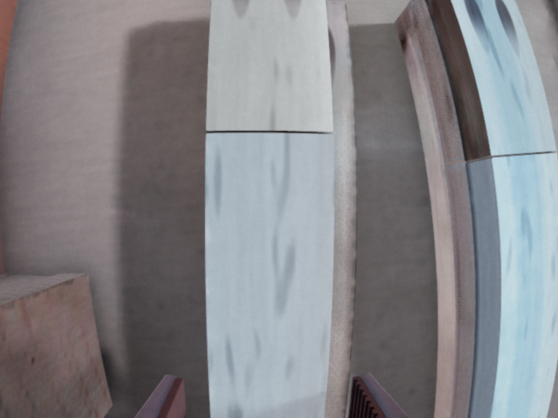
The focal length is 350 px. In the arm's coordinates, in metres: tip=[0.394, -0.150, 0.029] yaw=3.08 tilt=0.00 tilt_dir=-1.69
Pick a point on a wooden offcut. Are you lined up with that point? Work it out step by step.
Wooden offcut: at (424, 18)
Spot straight below the gripper: (267, 382)
Offset right in the picture: about 0.078 m
Offset up in the picture: about 0.167 m
Picture right, in the arm's axes = (cos(yaw), sin(yaw)) = (cos(3.08), sin(3.08)) = (-0.998, 0.062)
Picture up, in the arm's axes = (-sin(yaw), cos(yaw)) = (-0.062, -0.998)
Move = offset right * picture right + offset up * picture up = 0.078 * (-0.998, 0.062) + 0.167 * (-0.062, -0.998) = (-0.088, -0.162) m
New position = tip + move = (0.394, -0.150) + (-0.088, -0.162) = (0.306, -0.312) m
Distance to move = sqrt((-0.088)^2 + (-0.162)^2) = 0.184 m
Lined up (within 0.02 m)? 0.184 >= 0.02, so no
